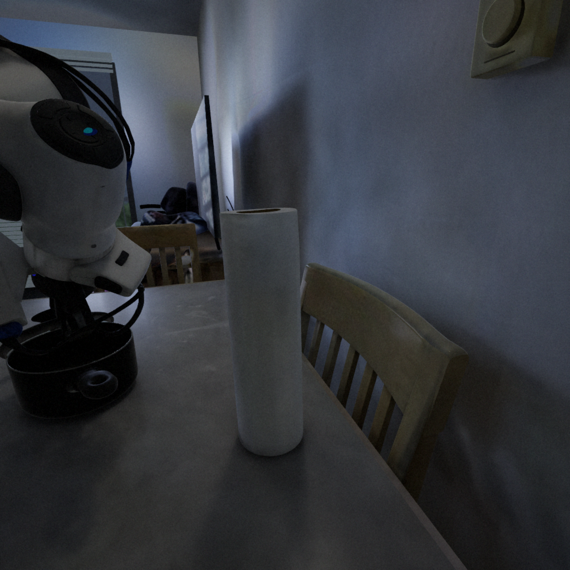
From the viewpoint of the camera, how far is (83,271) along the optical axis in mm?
372

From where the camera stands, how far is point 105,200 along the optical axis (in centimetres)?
31.3

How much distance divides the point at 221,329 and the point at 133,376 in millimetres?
238

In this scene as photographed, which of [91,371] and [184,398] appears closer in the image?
[91,371]

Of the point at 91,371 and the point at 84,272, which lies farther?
the point at 91,371

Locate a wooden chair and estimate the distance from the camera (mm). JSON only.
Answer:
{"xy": [152, 233], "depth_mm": 1408}

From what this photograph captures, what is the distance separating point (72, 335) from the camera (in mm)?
393

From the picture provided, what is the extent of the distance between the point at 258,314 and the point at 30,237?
24.2 centimetres

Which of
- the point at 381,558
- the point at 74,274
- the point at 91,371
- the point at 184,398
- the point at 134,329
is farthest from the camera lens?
the point at 134,329

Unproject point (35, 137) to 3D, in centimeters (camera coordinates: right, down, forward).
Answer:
(-19.4, -11.4, 26.2)

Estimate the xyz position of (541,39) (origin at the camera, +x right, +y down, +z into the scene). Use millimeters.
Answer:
(226, -215, 296)

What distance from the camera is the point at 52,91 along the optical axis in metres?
0.340

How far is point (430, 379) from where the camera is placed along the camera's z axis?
362 mm

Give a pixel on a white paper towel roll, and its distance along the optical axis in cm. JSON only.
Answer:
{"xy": [275, 276], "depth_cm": 33.4}

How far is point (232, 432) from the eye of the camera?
437mm

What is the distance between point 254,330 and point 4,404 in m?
0.433

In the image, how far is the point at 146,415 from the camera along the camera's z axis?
0.472 m

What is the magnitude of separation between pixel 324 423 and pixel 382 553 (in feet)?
0.547

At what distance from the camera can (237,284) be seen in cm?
34.0
